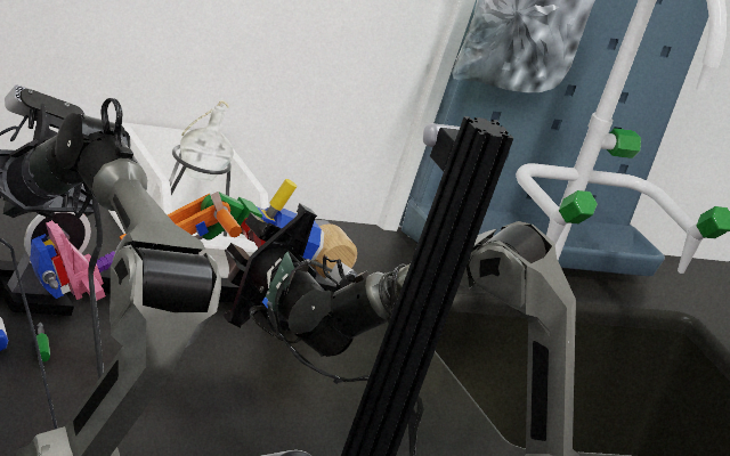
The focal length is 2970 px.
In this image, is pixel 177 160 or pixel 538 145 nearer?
pixel 177 160

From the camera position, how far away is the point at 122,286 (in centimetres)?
285.8

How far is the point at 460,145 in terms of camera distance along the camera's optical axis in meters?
2.98

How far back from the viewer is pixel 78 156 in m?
3.04

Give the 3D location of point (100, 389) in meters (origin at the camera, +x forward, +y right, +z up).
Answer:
(2.943, -0.262, -0.160)

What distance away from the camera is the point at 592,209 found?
3.89 meters

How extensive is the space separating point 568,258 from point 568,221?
1.041ft

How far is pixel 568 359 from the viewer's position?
328.2cm

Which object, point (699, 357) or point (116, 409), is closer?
point (116, 409)

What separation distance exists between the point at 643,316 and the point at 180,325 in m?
1.48

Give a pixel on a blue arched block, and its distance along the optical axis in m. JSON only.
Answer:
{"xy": [38, 247], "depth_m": 3.552}

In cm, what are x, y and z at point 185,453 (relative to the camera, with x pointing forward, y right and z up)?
(342.7, -20.7, -26.0)

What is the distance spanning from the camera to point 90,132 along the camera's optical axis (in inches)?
120.01

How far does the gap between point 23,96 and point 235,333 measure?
0.67 metres

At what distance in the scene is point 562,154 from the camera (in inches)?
167.01

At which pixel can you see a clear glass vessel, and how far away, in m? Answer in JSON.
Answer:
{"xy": [211, 147], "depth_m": 3.856}

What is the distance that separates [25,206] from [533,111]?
1.18m

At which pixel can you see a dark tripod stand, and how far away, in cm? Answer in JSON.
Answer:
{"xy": [227, 189], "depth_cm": 390.3}

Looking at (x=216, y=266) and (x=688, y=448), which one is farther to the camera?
(x=688, y=448)

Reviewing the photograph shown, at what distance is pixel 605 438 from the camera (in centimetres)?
431.3
